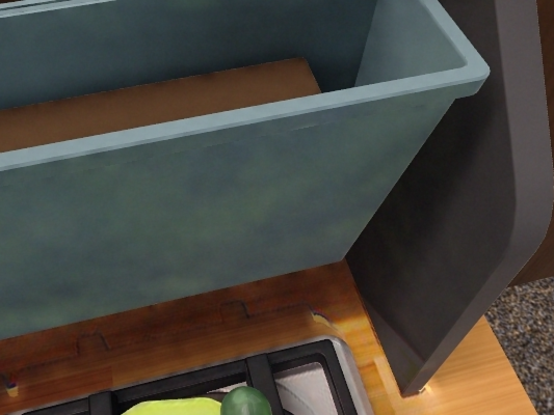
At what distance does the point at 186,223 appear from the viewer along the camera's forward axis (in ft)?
0.488

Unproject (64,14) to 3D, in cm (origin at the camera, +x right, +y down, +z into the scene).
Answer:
(-5.3, -4.9, 12.9)

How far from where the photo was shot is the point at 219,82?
153 mm

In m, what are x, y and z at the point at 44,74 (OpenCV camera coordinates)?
(-0.064, -0.037, 0.141)

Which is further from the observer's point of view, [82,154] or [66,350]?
[66,350]

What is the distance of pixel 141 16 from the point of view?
13.6 cm

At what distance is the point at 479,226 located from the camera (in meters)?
0.145

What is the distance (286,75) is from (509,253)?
7.9cm

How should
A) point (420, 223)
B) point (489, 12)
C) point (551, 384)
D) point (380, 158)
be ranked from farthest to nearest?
1. point (551, 384)
2. point (420, 223)
3. point (380, 158)
4. point (489, 12)

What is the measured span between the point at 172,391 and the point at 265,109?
5.96 inches

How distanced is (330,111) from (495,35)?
0.045 m

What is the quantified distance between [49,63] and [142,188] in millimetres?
48

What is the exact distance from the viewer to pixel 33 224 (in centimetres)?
12.6

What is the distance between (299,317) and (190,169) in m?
0.155

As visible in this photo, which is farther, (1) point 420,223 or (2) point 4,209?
(1) point 420,223

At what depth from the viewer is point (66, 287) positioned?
0.169 m

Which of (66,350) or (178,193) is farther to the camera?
(66,350)

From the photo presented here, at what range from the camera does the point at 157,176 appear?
0.121 m

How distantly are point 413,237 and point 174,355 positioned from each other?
0.129m

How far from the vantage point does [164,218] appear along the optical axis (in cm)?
14.2

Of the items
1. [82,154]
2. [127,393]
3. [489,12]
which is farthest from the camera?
[127,393]

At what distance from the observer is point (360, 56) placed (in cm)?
16.9

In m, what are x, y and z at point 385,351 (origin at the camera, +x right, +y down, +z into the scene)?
(0.051, 0.068, 0.248)
